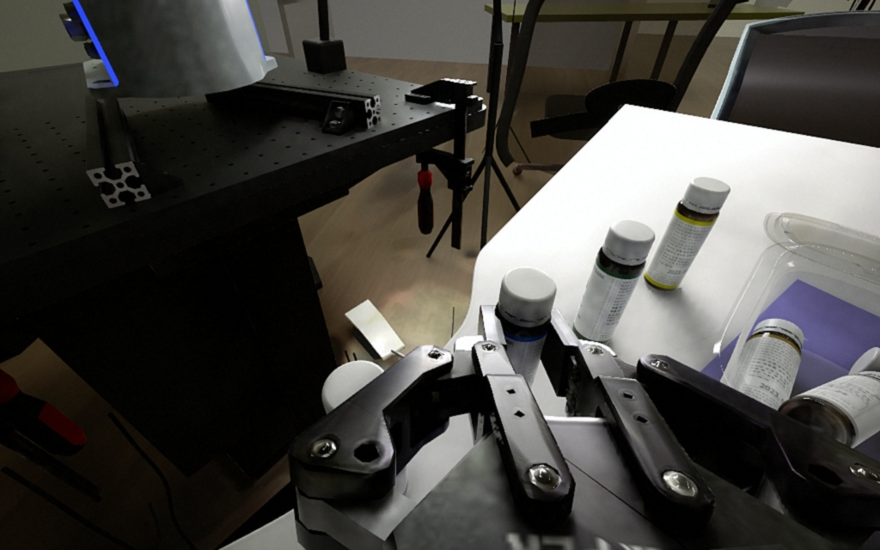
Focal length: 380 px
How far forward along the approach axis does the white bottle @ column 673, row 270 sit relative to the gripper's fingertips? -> about 8.9 centimetres
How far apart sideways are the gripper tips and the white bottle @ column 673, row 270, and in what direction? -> 11.9 centimetres to the right
